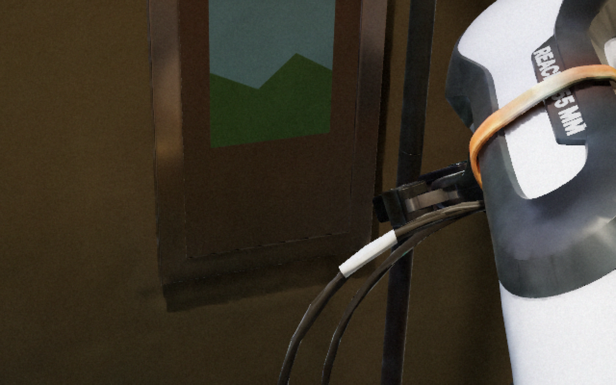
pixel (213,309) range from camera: 98 centimeters
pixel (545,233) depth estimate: 31 centimeters
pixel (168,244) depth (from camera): 90 centimeters
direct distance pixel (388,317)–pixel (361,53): 24 centimeters
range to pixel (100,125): 85 centimeters
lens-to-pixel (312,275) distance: 100 centimeters
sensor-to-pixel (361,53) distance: 88 centimeters
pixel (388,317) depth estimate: 81 centimeters
